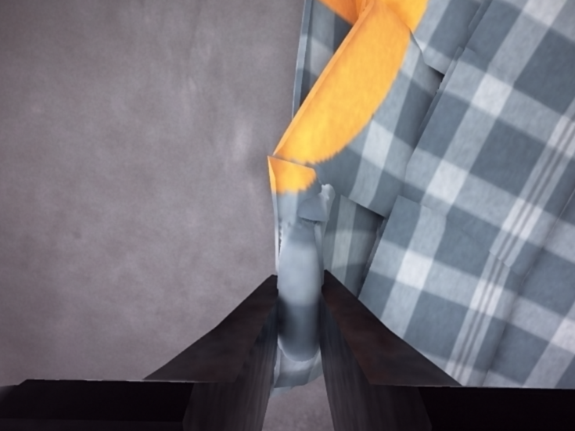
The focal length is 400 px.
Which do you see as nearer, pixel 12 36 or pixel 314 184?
pixel 314 184

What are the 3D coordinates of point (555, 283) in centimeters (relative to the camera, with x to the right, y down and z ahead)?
(12.8, 3.2, 18.9)

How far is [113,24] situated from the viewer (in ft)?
0.677

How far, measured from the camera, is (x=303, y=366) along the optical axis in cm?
14.2

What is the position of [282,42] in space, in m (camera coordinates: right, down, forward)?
(-0.003, -0.086, 0.198)

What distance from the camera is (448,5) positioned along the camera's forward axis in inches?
6.61

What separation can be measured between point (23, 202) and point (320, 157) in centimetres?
18.5

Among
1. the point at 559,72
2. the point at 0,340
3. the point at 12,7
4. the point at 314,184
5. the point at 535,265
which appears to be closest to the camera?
the point at 314,184

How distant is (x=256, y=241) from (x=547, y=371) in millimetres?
159

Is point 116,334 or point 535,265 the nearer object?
point 535,265

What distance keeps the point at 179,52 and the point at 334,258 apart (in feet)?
0.446

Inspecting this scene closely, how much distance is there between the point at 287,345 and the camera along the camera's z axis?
115mm

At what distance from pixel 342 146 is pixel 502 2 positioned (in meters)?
0.093

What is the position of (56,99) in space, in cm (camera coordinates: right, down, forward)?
(-12.5, -6.3, 21.6)

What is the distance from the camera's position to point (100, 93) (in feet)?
0.697

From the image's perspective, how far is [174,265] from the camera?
0.725ft

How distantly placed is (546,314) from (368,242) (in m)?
0.098

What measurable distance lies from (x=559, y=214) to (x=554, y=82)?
0.191 ft

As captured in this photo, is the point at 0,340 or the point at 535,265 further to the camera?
the point at 0,340

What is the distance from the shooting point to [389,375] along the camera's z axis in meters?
0.074

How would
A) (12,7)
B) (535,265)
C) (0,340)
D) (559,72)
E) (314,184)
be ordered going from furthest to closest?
(0,340) > (12,7) > (535,265) > (559,72) > (314,184)

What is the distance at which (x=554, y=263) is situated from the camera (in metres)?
0.188

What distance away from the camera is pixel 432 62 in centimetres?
17.1
